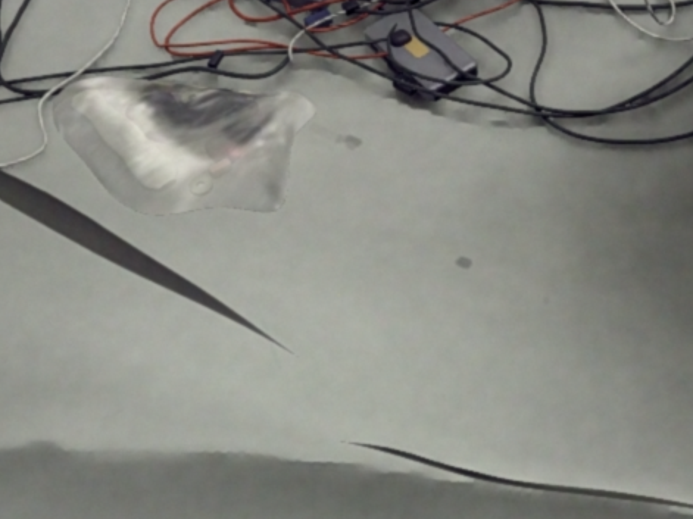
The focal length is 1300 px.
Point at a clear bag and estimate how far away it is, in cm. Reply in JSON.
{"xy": [171, 169], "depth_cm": 118.6}
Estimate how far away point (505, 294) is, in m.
1.10
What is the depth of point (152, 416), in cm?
104.5
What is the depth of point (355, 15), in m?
1.35
